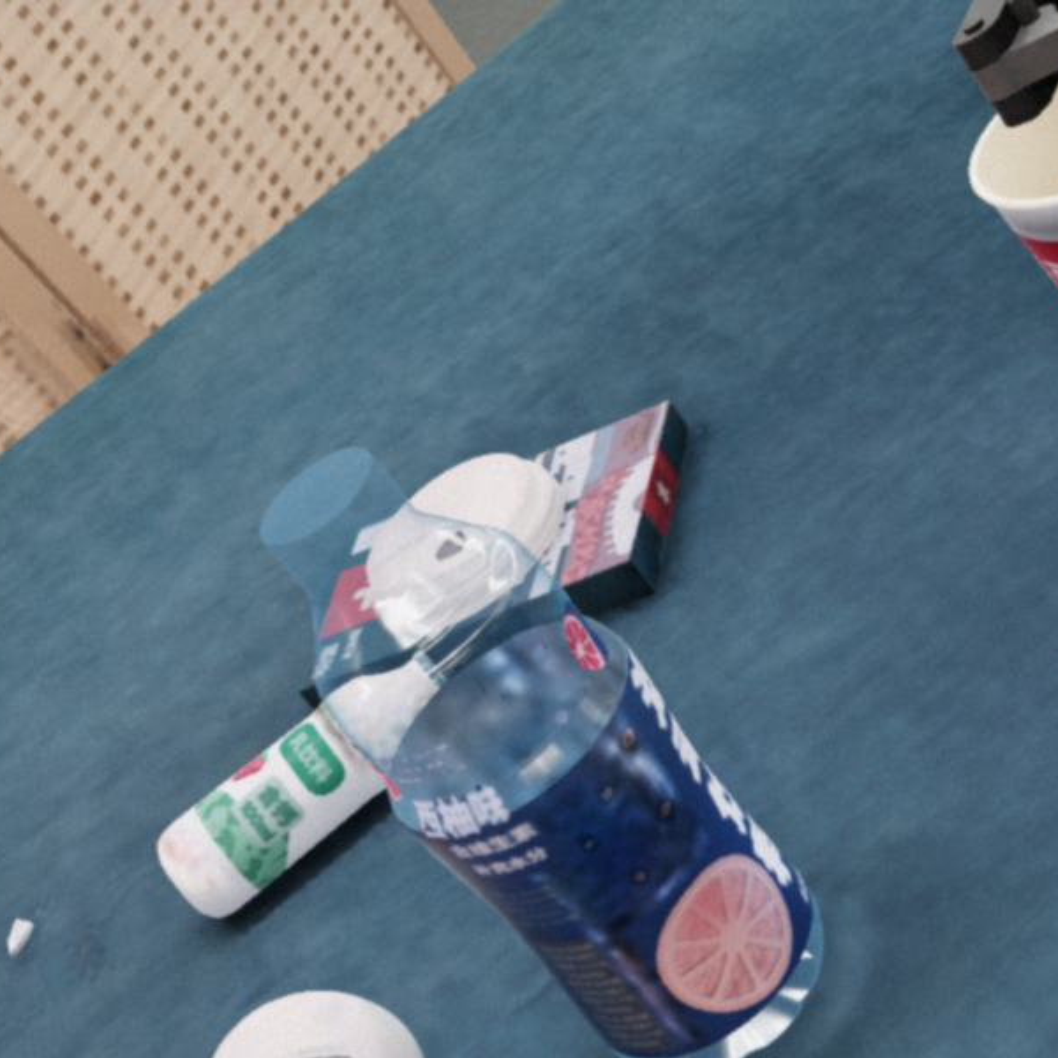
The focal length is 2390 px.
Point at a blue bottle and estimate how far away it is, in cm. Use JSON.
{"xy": [485, 672], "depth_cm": 57.0}
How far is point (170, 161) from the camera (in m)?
1.65
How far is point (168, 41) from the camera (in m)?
1.67
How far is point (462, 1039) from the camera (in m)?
0.72
